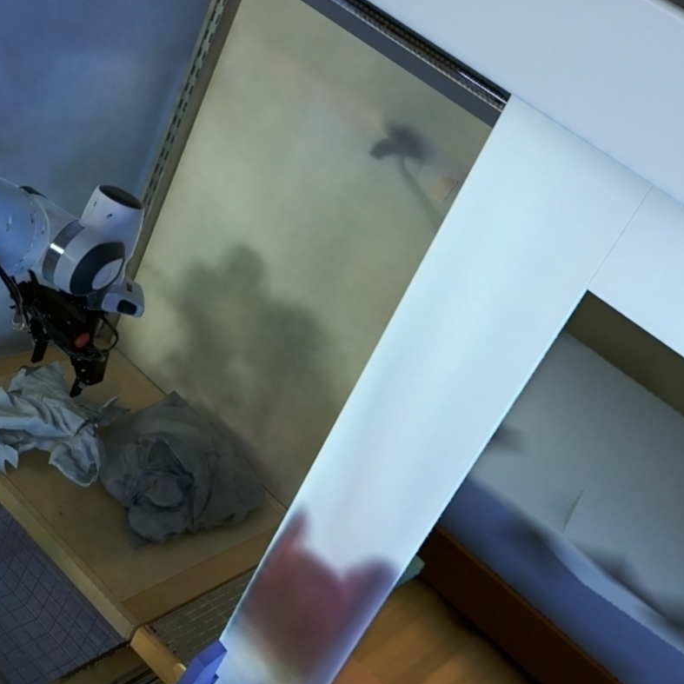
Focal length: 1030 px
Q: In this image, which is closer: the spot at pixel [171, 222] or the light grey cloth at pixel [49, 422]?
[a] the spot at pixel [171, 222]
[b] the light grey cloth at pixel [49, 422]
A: b
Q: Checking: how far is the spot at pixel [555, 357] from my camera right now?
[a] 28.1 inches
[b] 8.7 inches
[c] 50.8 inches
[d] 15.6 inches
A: a
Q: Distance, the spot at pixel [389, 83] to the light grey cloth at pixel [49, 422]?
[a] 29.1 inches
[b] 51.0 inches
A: a
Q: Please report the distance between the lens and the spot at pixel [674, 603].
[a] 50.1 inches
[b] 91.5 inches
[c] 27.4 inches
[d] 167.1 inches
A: c
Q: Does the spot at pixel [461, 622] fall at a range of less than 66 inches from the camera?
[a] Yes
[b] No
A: a
